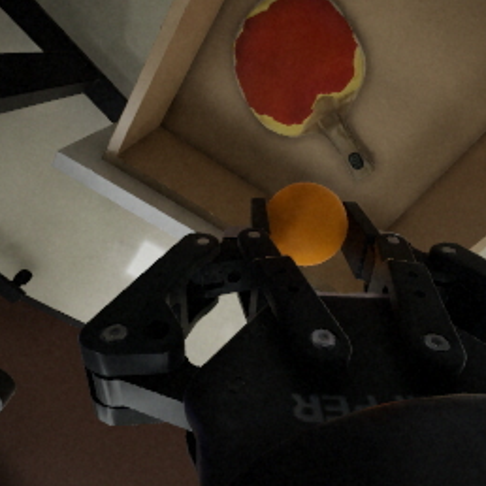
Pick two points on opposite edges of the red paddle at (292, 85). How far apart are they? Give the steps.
Physical span ≈ 15.3 cm
Edge pixels: (241, 91), (363, 79)
Span in pixels = √((363 - 241)² + (91 - 79)²) = 123 px
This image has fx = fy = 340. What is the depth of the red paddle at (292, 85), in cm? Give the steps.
Depth = focal length · physical span / span in pixels = 340 · 15.3 / 123 = 42.3 cm
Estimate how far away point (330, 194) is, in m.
0.15
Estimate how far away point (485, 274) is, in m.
0.11
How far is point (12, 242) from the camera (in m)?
1.19
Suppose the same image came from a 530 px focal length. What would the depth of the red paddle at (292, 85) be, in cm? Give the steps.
Depth = focal length · physical span / span in pixels = 530 · 15.3 / 123 = 65.9 cm
